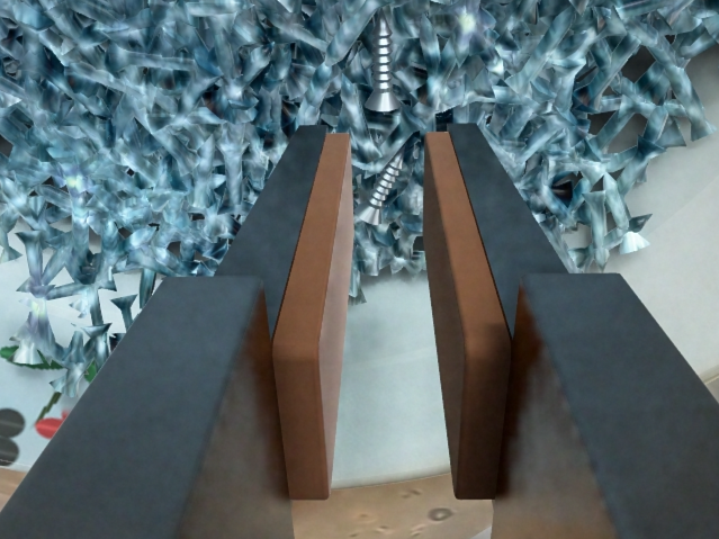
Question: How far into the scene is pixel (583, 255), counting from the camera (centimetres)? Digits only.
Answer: 10

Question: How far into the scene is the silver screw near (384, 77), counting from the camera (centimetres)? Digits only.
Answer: 9

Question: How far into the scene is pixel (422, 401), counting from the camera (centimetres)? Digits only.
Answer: 12

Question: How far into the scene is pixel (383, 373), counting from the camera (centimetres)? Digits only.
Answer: 12

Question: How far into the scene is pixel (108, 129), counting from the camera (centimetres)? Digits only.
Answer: 10

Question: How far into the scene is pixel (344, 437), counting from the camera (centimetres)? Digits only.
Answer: 12

